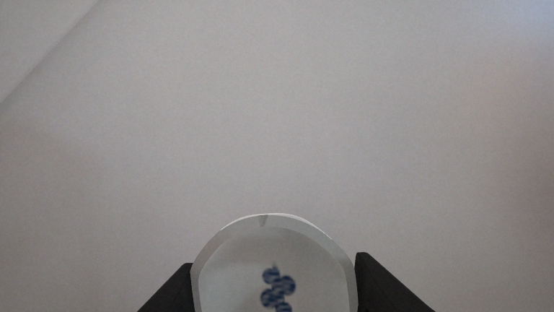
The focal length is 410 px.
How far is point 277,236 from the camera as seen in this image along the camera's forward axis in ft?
0.368

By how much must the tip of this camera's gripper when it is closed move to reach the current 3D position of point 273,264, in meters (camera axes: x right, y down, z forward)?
(-0.001, -0.002, 0.004)

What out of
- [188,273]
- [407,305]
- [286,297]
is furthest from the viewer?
[286,297]

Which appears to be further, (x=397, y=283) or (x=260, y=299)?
(x=260, y=299)

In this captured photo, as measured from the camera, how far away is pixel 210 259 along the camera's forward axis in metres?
0.106

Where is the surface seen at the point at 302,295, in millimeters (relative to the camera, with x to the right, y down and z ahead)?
(8, 42, 123)

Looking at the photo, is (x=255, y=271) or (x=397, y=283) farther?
(x=255, y=271)

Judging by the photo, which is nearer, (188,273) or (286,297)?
(188,273)

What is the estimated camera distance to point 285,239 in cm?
11.3

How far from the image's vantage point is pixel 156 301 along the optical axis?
0.291 ft

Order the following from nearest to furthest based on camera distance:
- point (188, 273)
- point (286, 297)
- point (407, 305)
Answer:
point (407, 305), point (188, 273), point (286, 297)

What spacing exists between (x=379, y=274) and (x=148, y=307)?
0.052 meters

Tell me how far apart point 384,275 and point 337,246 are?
1.3cm

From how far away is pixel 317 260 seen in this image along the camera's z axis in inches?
4.47

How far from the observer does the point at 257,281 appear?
122 mm

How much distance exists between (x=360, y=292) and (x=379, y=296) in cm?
1.8

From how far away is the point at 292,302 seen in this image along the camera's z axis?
126 millimetres

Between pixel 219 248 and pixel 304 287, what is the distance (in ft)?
0.106

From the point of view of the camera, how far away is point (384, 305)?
8.6 centimetres

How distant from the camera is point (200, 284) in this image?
10.7 cm

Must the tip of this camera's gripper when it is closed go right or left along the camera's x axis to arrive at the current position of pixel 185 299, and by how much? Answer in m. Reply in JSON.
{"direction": "left", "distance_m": 0.022}

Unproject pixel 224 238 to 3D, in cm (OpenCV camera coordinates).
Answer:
(-1.3, 2.0, 9.9)

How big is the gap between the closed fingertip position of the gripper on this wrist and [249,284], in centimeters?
1.1

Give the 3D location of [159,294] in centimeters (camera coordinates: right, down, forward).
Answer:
(-2.7, 3.1, 9.2)
